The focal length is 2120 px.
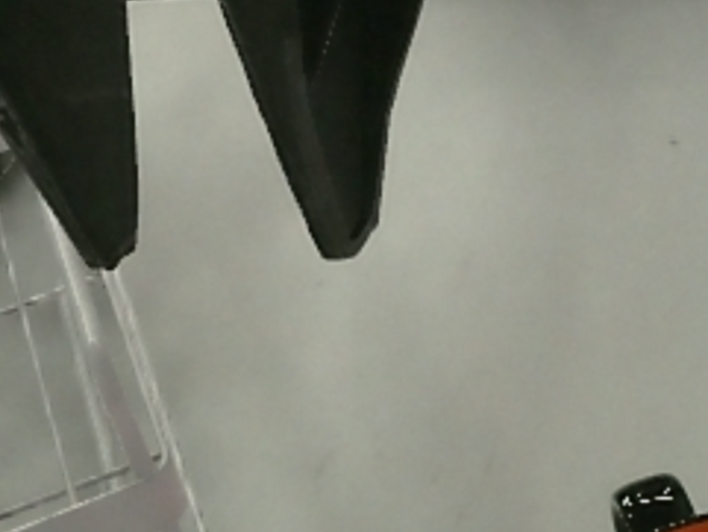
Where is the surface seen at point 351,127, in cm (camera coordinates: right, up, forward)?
(-0.1, 2.5, 38.0)

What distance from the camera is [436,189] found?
70.6 cm

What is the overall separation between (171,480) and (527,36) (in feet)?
1.149

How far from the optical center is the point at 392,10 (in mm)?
381

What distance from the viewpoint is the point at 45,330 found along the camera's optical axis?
693 mm

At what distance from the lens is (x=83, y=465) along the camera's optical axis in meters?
0.636

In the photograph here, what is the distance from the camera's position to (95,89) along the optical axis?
0.399 meters

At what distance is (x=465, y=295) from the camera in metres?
0.659

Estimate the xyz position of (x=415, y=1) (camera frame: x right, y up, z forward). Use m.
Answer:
(0.011, 0.047, 0.379)

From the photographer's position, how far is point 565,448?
0.596 m

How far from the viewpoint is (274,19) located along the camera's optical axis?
0.342 m

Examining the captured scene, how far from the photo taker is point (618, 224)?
66.9cm

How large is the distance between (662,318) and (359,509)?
0.359 ft

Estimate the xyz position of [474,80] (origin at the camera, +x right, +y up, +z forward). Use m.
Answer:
(0.043, 0.066, 0.752)
